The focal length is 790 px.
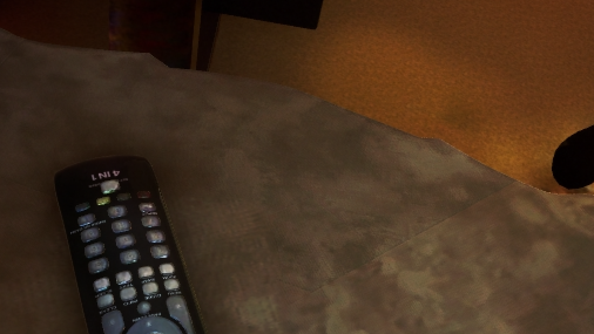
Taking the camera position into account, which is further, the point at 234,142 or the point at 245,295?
the point at 234,142

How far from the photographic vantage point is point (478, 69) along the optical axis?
4.631 ft

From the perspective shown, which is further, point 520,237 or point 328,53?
point 328,53

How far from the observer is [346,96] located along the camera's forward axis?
1.31 metres

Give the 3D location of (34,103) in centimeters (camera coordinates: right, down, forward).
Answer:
(-14.4, -3.5, 43.2)

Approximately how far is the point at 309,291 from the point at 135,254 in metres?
0.09

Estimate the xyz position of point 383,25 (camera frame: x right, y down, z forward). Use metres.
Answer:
(0.158, -0.261, 1.445)

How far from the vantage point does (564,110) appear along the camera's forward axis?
138.1 cm

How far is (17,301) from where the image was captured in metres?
0.36

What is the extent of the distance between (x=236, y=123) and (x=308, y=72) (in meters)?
0.89

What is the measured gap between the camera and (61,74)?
45.0cm

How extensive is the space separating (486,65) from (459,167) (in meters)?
1.01

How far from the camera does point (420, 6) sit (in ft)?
4.92

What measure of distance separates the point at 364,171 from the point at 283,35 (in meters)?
0.97

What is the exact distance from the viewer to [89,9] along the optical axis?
4.382 ft

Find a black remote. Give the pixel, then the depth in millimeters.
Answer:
[129,254], 351 millimeters

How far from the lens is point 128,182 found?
379mm

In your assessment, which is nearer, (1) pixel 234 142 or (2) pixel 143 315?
(2) pixel 143 315
